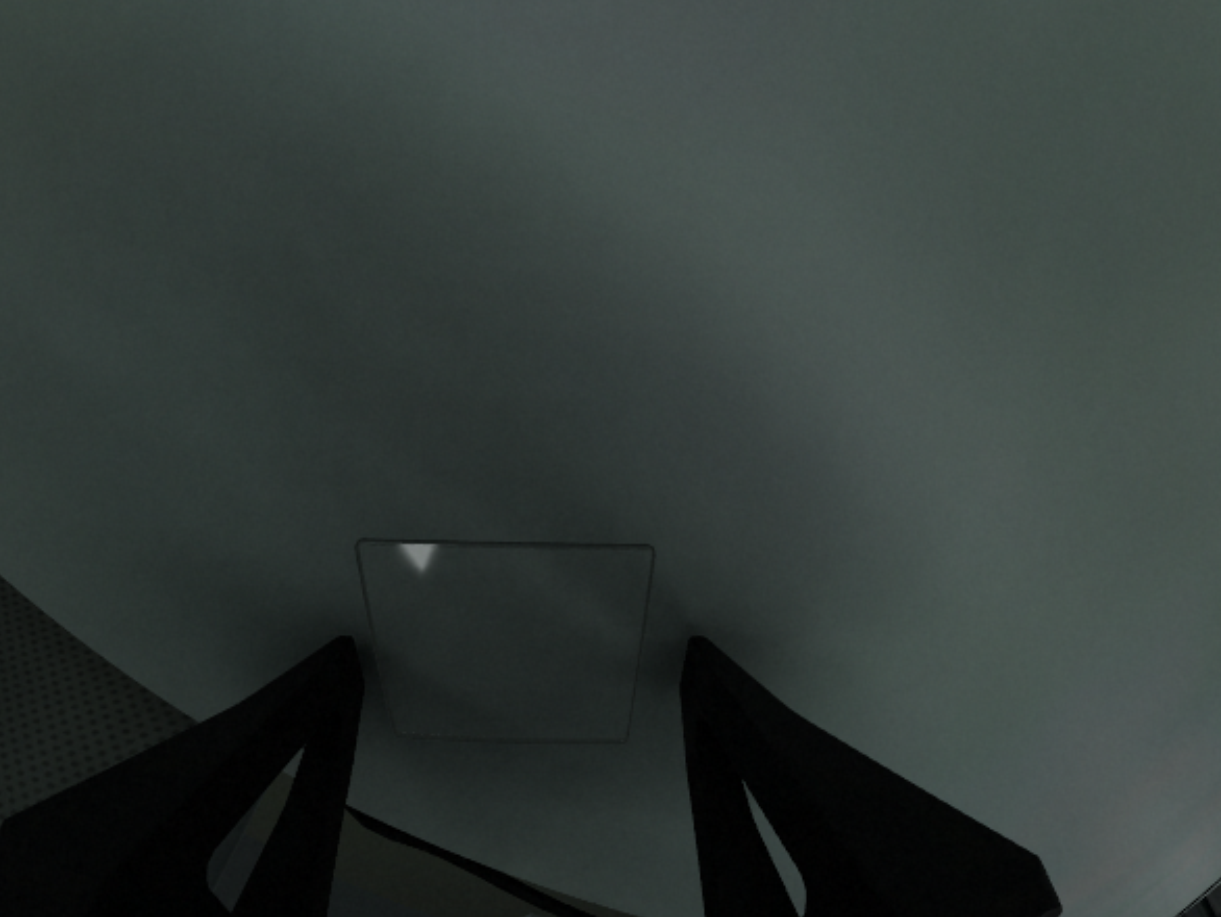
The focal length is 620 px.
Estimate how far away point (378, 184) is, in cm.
7.3
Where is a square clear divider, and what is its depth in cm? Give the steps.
Location: (434, 617)
Opposite edges: (371, 640), (643, 646)
Apparent size = sqrt((643 - 371)^2 + (646 - 640)^2) = 272 px
Actual size ≈ 5.1 cm
Distance = focal length * actual size / apparent size = 620 * 5.1 / 272 = 11.6 cm
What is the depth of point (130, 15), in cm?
5.5
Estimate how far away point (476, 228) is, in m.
0.08
